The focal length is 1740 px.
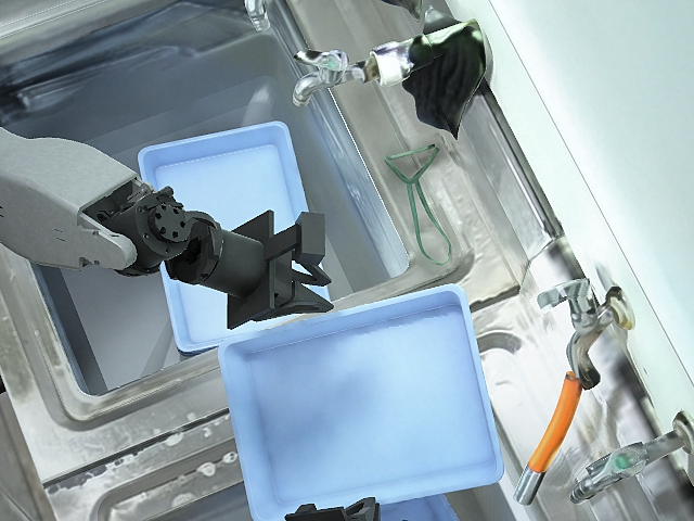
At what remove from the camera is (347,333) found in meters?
1.80

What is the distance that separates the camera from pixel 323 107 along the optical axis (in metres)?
2.12

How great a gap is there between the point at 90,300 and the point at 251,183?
25.8cm

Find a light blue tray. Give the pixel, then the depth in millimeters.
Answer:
[408,432], 1770 millimeters

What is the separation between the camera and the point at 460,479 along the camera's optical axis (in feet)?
5.66

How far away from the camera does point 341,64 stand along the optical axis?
1.78 metres

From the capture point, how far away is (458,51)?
1.83 meters

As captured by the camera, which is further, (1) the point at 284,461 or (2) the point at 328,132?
(2) the point at 328,132

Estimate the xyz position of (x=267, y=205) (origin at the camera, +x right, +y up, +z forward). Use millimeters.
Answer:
(-104, 71, 2266)

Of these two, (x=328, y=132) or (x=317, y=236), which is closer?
(x=317, y=236)

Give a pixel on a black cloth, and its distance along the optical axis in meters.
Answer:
(463, 68), 1.829 meters

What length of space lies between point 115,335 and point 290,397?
1.494 ft

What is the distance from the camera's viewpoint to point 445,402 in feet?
5.75

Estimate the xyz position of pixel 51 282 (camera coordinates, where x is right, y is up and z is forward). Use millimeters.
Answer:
(-379, -28, 2226)

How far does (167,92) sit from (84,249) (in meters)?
0.73

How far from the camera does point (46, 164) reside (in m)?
1.60

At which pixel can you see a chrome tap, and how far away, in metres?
(619, 312), 1.718 metres

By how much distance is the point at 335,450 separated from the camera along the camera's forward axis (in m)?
1.81

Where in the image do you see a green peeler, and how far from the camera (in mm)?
(416, 181), 1997 mm

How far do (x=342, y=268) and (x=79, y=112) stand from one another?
1.288ft
